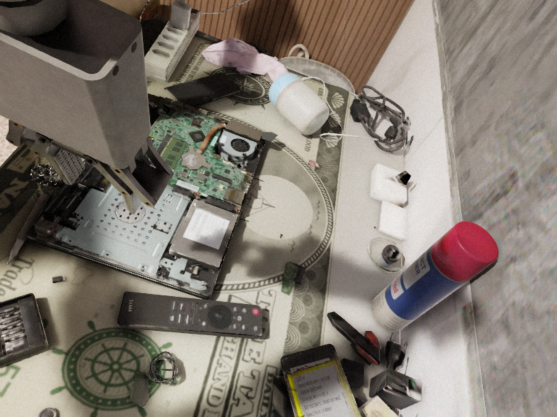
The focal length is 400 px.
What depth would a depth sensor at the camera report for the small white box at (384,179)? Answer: About 758 millimeters
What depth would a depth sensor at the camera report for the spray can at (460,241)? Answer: About 441 millimeters
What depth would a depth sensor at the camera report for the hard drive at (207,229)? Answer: About 567 millimeters
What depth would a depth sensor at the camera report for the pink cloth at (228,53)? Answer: About 880 millimeters
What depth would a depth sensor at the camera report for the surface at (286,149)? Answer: About 764 millimeters
